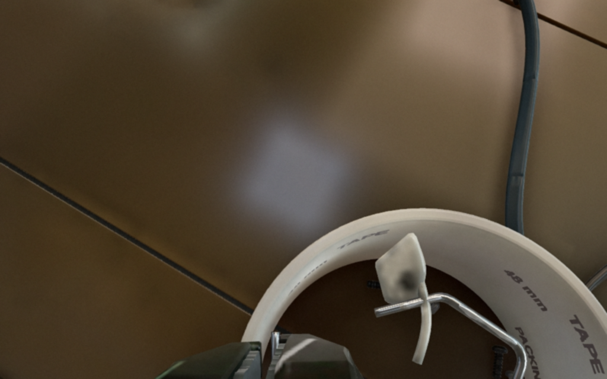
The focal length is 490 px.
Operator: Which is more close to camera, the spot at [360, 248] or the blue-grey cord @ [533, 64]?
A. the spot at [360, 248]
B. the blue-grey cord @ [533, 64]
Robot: A
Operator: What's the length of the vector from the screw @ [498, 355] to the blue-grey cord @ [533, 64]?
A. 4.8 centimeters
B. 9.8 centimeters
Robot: B
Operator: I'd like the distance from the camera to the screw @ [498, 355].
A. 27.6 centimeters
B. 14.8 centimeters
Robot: B
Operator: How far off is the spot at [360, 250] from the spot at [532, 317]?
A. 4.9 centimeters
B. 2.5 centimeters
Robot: A
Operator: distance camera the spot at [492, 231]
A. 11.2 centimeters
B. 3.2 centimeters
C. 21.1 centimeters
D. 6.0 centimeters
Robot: A
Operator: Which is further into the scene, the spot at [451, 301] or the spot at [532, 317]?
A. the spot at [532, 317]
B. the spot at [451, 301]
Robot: A
